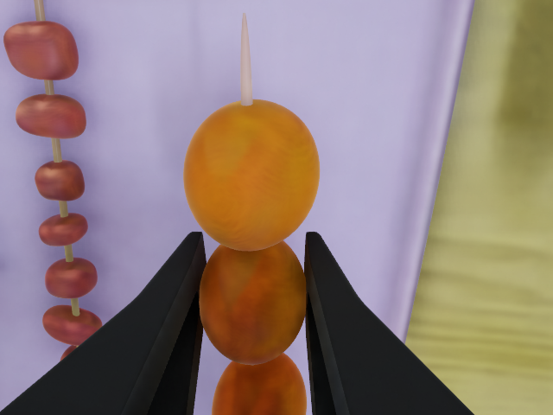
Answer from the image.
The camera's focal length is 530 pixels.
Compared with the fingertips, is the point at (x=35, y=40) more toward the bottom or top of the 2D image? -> top
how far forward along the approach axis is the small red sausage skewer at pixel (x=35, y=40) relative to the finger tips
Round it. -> about 4 centimeters
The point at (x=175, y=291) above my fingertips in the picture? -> no
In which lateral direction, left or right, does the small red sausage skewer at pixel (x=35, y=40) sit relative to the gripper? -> left
